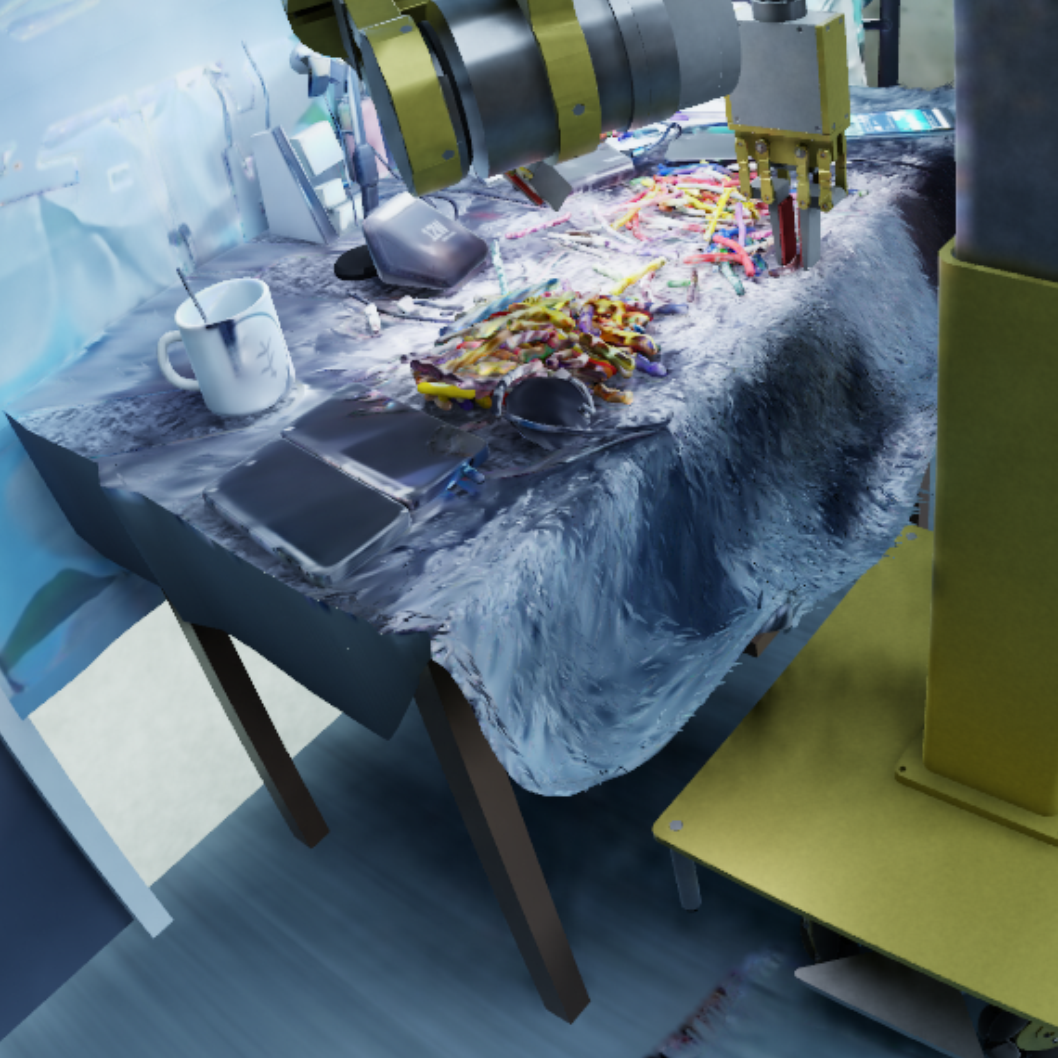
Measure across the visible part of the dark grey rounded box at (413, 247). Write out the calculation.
True span ≈ 9.9 cm
Edges: (367, 219), (462, 278)
Span in the image = √((462 − 367)² + (278 − 219)²) = 112 px
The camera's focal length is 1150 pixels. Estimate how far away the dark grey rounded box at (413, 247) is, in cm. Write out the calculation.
Depth = focal length × true span ÷ span in the image = 1150 × 9.9 ÷ 112 = 101.7 cm
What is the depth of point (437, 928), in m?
1.23
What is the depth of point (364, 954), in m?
1.20
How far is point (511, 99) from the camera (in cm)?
42.4
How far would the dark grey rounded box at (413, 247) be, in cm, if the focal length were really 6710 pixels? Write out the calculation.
Depth = focal length × true span ÷ span in the image = 6710 × 9.9 ÷ 112 = 593.1 cm
